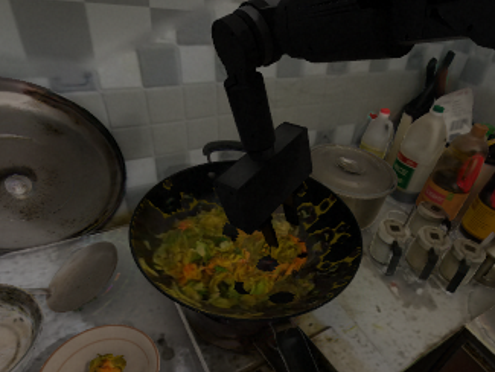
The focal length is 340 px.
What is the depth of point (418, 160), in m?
0.963
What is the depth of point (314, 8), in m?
0.269
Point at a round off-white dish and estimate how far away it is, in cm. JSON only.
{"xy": [73, 359], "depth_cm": 54.0}
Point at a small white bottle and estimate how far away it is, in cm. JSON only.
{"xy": [375, 141], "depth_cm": 105.6}
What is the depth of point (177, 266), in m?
0.536
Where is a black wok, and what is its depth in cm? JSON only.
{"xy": [160, 218], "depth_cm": 57.5}
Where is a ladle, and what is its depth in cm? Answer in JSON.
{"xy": [81, 269], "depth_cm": 69.2}
